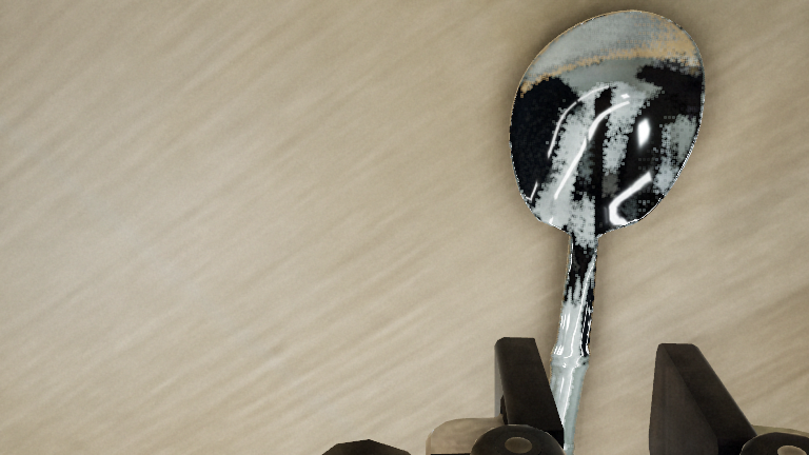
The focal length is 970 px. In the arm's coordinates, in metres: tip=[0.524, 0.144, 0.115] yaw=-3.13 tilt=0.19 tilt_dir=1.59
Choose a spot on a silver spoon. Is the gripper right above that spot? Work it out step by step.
Silver spoon: at (606, 121)
Going straight down, the gripper lands at: (572, 304)
Error right in the image: about 0.004 m
Error up in the image: about 0.037 m
Image right, in the arm's axes = (cos(yaw), sin(yaw)) = (cos(-3.13), sin(-3.13)) = (-1.000, -0.012)
Image up, in the arm's axes = (-sin(yaw), cos(yaw)) = (0.012, -1.000)
Move = error right * image right + error up * image up = 0.004 * (-1.000, -0.012) + 0.037 * (0.012, -1.000) = (-0.004, -0.037) m
Target = tip + move = (0.524, 0.144) + (-0.004, -0.037) = (0.520, 0.107) m
Length of the move = sqrt((-0.004)^2 + (-0.037)^2) = 0.037 m
Lined up (within 0.02 m)? 0.037 >= 0.02, so no
